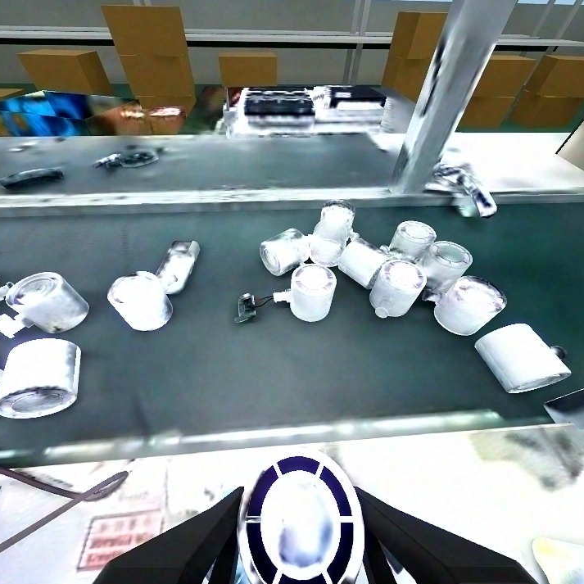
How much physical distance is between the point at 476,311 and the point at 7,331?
1.666 ft

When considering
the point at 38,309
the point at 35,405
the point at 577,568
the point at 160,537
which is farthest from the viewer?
the point at 38,309

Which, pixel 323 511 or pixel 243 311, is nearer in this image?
pixel 323 511

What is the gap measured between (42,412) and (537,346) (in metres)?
0.48

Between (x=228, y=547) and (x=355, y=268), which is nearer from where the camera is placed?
(x=228, y=547)

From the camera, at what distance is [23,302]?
254 mm

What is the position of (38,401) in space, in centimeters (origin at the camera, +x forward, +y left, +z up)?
(21.0, 22.4, -9.7)

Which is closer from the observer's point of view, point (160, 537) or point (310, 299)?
point (160, 537)

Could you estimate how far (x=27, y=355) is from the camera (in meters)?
0.21

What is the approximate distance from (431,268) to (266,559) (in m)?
0.34

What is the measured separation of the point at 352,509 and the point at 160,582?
8.3 centimetres

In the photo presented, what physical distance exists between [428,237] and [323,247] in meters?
0.15

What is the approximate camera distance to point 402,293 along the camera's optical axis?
0.29 meters

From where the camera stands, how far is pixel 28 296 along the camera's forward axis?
0.850 feet

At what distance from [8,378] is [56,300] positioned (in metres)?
0.09

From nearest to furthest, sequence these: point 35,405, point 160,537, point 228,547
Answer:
point 160,537 < point 228,547 < point 35,405

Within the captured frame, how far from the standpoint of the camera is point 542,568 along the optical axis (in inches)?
6.50

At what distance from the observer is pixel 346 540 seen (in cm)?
10.0

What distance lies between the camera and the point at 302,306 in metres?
0.29

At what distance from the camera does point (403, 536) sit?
0.07 meters

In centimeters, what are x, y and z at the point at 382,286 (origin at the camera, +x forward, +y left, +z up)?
(29.9, -11.1, 0.7)

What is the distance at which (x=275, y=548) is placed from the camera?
0.312ft

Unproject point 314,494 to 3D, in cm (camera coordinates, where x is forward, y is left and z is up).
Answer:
(10.6, -1.0, -8.8)
